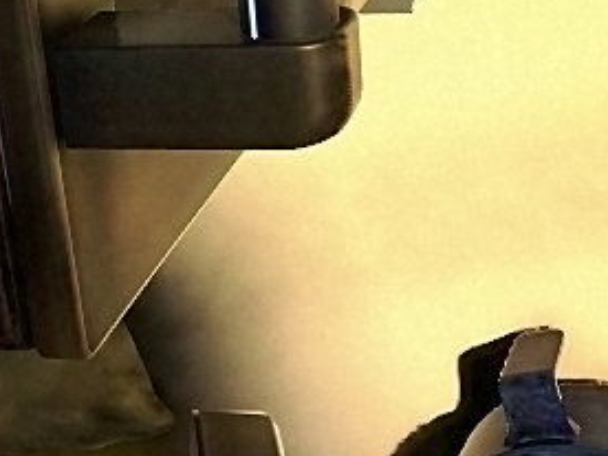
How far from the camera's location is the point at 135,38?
0.222 m

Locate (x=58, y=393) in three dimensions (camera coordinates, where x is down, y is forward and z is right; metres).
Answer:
(0.068, 0.561, -0.100)

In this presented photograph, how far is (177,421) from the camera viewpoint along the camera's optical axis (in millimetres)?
568

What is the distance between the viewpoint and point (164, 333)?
550 mm

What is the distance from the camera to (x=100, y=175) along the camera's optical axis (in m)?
0.243

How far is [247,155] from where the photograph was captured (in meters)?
0.504

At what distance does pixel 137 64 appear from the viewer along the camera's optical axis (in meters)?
0.219

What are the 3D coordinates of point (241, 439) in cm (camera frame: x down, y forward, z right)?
(1.6, 10.8, -0.5)

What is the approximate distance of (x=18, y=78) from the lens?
21.9 centimetres

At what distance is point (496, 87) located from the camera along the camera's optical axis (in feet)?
1.535

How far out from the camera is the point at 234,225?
1.702 feet
